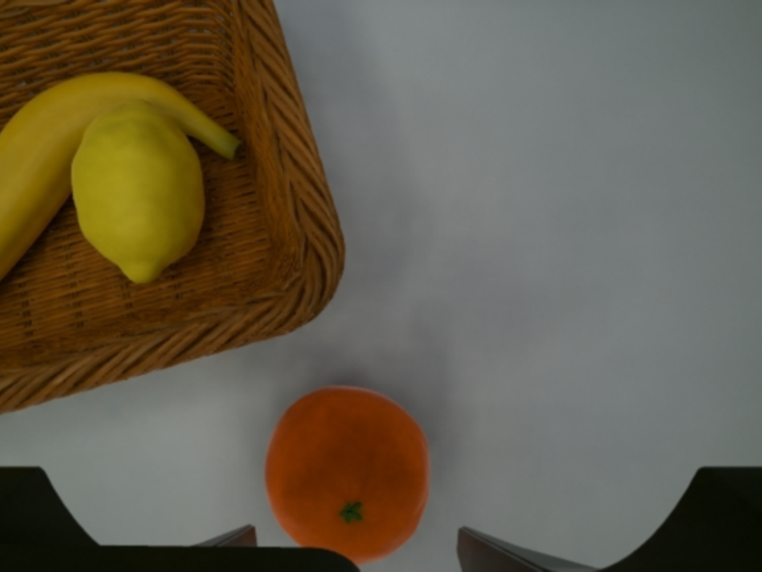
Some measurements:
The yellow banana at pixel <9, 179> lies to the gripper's left.
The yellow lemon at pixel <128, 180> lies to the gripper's left.
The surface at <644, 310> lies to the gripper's right.
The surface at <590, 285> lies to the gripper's right.
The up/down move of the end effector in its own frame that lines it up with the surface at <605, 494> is 36 millimeters down.
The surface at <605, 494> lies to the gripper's right.
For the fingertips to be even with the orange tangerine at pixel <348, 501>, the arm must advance 13 millimeters.
